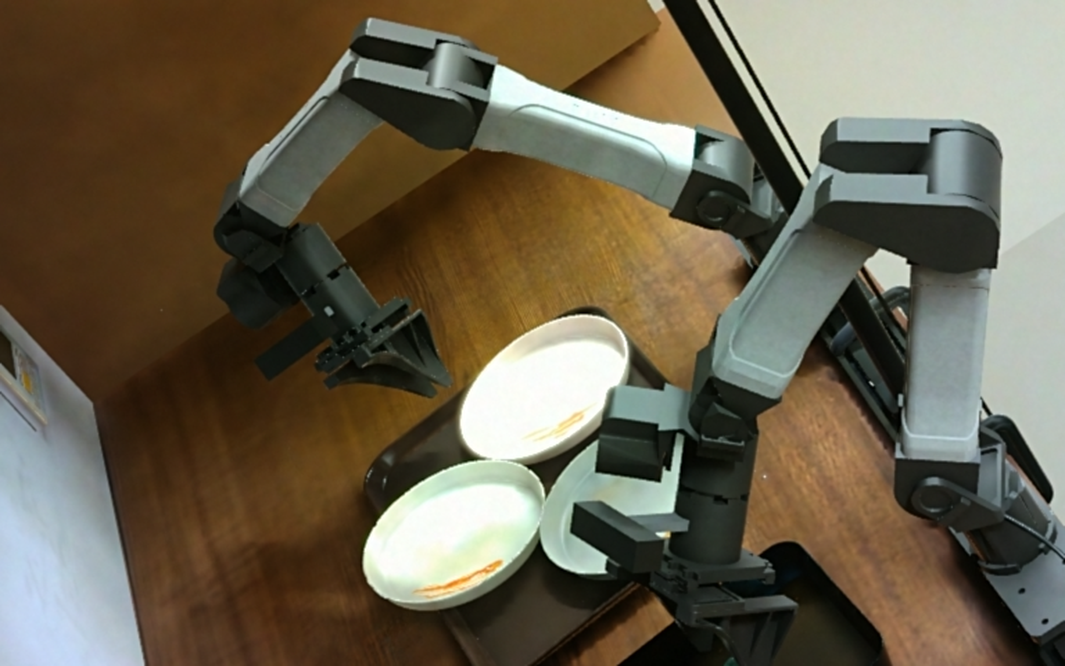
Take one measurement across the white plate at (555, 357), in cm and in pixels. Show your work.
Physical size: about 18.4 cm
Edges: (471, 448), (622, 335)
Apparent size = sqrt((622 - 471)^2 + (448 - 335)^2) = 189 px
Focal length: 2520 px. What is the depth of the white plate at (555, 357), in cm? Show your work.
Depth = focal length * physical size / apparent size = 2520 * 18.4 / 189 = 245.3 cm
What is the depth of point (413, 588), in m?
2.336
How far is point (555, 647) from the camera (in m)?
2.188
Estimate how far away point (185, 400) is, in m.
2.819
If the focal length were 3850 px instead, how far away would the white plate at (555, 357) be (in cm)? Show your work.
Depth = focal length * physical size / apparent size = 3850 * 18.4 / 189 = 374.8 cm
